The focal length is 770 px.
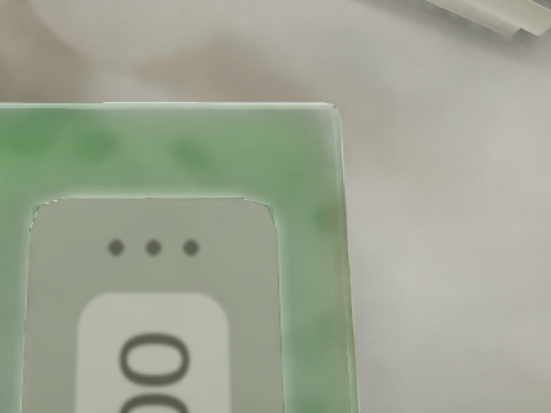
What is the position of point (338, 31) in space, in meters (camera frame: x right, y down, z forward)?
(0.017, -0.048, 0.214)

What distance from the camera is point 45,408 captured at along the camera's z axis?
105 millimetres

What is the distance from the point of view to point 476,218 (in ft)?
0.680

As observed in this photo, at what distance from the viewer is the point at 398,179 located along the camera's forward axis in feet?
0.679

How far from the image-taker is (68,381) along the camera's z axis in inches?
4.20

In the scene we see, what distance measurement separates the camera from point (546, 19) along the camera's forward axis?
19.7cm

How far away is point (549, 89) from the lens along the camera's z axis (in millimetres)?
218

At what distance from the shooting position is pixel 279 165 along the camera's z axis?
0.118m

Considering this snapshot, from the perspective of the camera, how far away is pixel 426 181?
20.8cm

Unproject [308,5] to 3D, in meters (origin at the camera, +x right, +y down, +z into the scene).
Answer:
(0.009, -0.056, 0.214)

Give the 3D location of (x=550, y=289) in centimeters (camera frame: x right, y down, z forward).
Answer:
(6.7, 2.0, 20.6)

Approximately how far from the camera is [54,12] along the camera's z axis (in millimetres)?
204
